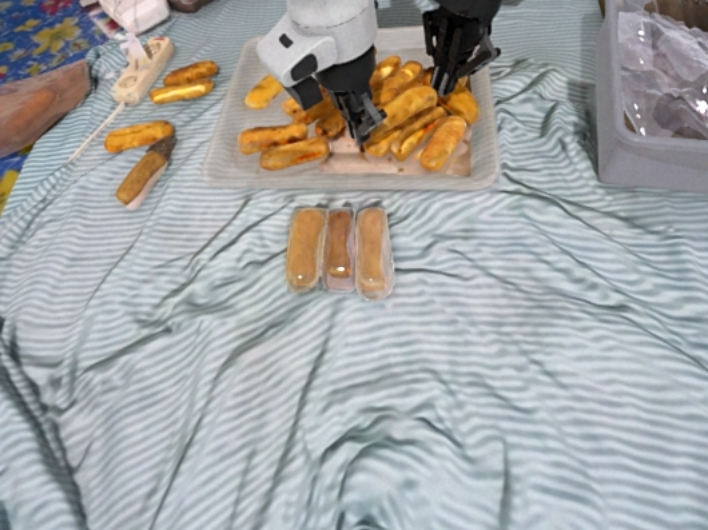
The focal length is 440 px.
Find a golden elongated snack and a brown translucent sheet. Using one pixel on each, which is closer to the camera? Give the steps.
Golden elongated snack: at (315, 150), depth: about 70.4 cm
Brown translucent sheet: at (34, 98), depth: about 87.8 cm
Comparison: 70.4 < 87.8
Closer to the camera: golden elongated snack
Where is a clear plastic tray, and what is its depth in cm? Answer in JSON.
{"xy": [247, 174], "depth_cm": 73.0}
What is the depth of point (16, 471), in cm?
49.9
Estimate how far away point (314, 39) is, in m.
0.438
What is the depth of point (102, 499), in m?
0.485
